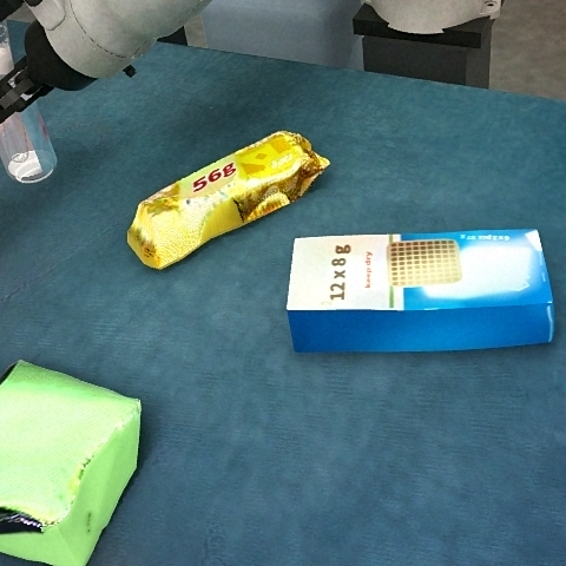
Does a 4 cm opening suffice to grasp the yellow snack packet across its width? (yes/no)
No
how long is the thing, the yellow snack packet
20.5 cm
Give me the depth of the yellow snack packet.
84.6 cm
